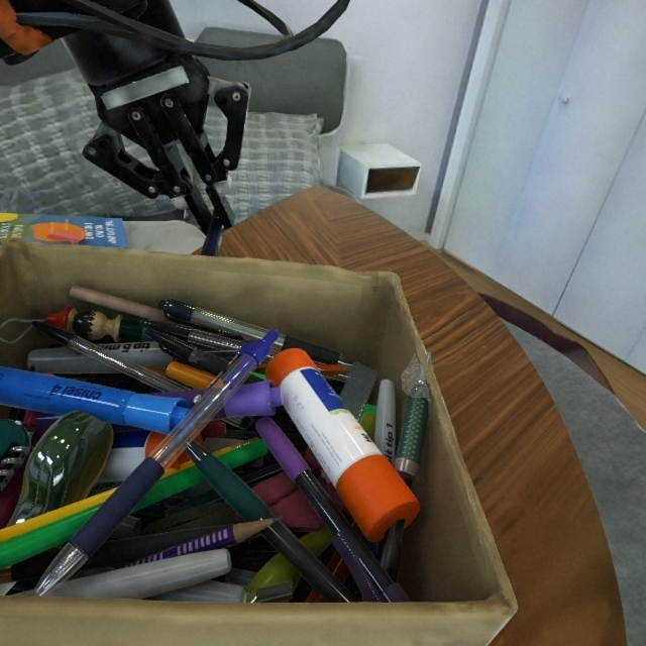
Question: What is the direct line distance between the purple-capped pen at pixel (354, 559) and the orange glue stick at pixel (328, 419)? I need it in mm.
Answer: 60 mm

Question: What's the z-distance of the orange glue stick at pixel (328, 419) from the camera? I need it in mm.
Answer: 224 mm

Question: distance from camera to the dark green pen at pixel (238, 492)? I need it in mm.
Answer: 204 mm

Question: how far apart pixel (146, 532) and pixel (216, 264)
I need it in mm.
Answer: 151 mm

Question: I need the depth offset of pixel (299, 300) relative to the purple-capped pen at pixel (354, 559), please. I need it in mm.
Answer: 118 mm

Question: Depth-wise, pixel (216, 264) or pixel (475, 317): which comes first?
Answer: Pixel (216, 264)

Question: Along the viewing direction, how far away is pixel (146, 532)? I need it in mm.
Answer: 208 mm

